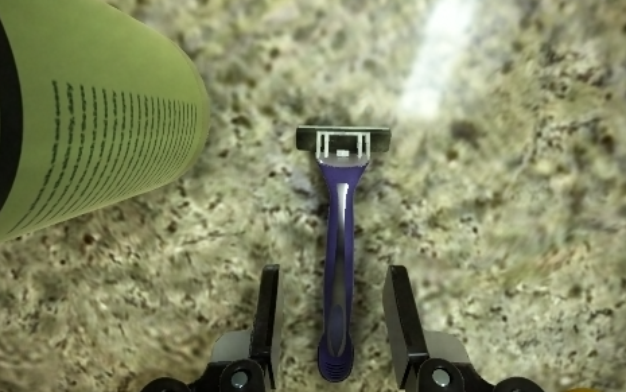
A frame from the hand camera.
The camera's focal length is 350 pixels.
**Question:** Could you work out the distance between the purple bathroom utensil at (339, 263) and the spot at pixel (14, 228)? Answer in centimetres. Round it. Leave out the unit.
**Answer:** 10

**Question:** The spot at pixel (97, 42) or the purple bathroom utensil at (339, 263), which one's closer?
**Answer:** spot at pixel (97, 42)

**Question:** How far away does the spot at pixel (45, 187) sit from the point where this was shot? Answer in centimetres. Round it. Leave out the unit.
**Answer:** 7

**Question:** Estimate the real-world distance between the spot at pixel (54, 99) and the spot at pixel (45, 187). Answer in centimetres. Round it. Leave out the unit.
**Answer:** 2

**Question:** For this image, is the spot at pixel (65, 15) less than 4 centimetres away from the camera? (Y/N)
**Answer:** N

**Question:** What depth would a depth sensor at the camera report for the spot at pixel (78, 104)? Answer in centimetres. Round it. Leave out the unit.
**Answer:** 7

